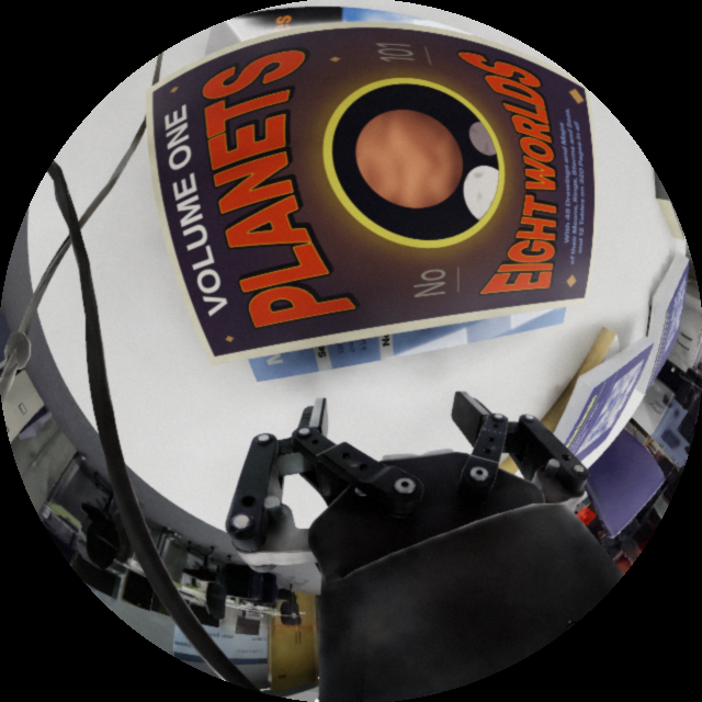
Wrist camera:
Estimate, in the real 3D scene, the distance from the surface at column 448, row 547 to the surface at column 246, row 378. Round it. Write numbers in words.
six inches
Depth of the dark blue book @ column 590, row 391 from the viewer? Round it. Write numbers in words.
five inches
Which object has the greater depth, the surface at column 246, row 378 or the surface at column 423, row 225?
the surface at column 246, row 378
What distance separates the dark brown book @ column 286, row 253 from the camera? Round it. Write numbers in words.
three inches
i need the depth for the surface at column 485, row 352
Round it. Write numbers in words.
six inches
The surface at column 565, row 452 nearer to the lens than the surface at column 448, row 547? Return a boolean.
false
